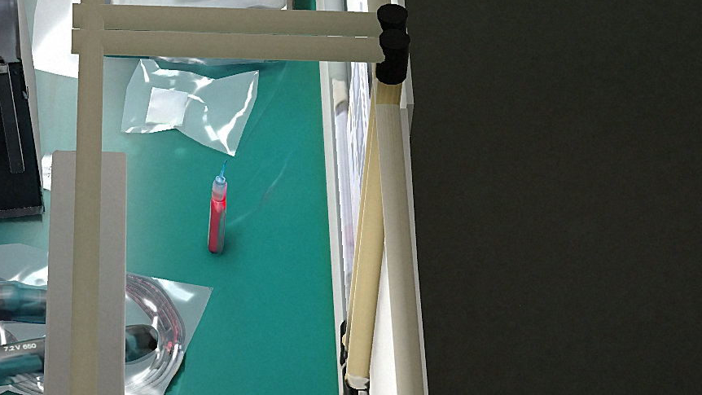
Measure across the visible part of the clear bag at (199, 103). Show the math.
Physical size ≈ 19.3 cm
Edge pixels: (127, 87), (249, 114)
Size in the image = √((249 - 127)² + (114 - 87)²) = 125 px
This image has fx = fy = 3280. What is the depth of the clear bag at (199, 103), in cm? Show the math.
Distance from the camera = focal length × physical size / size in the image = 3280 × 19.3 / 125 = 506.4 cm
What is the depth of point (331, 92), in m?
4.36
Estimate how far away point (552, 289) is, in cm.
588.8
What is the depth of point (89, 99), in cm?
351.7
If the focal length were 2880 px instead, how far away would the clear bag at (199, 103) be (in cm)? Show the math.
Distance from the camera = focal length × physical size / size in the image = 2880 × 19.3 / 125 = 444.7 cm
